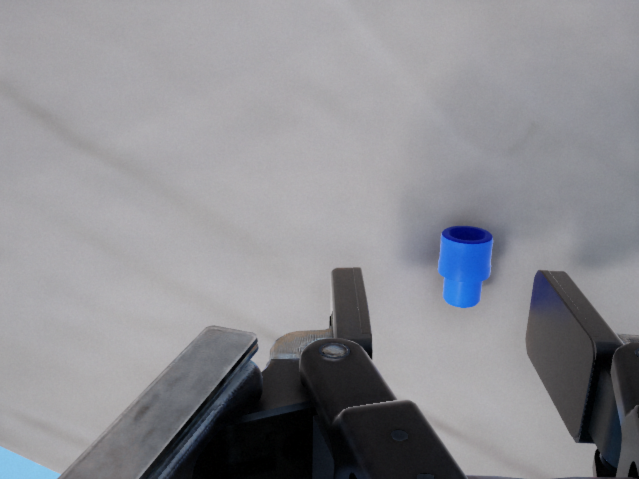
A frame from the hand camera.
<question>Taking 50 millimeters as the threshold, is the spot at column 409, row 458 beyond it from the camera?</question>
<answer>Yep</answer>
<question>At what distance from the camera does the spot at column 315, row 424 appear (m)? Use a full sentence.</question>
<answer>The range from the camera to the spot at column 315, row 424 is 0.116 meters.</answer>
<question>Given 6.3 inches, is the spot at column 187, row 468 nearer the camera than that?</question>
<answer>Yep</answer>
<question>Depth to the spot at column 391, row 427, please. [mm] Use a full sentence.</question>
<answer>The spot at column 391, row 427 lies at roughly 98 millimeters from the camera.</answer>
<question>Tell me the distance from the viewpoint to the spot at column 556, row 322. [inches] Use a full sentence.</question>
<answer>Seen from the camera, the spot at column 556, row 322 lies at a depth of 6.0 inches.</answer>
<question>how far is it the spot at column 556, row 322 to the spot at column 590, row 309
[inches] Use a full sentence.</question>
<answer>Measured in 3D, the distance from the spot at column 556, row 322 to the spot at column 590, row 309 is 0.3 inches.</answer>
